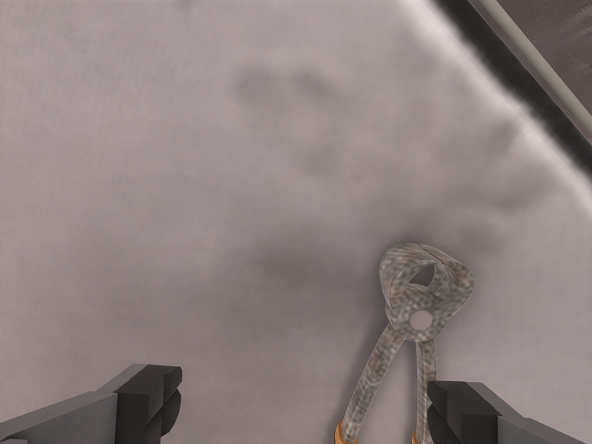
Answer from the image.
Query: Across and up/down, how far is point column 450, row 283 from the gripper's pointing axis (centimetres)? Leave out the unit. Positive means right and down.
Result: [5.9, -3.1]
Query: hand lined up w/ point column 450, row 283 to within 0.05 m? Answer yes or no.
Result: No.
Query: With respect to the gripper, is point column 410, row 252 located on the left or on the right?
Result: right
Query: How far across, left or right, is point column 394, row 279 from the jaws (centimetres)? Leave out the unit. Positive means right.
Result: 3.5
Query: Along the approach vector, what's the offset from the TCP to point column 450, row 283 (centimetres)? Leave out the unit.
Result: 2.1
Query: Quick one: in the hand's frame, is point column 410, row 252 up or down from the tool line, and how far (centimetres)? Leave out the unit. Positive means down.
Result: -4.4
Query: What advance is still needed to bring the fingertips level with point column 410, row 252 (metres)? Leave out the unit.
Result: 0.020
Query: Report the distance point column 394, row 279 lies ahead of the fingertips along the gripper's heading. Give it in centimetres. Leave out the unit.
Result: 1.5
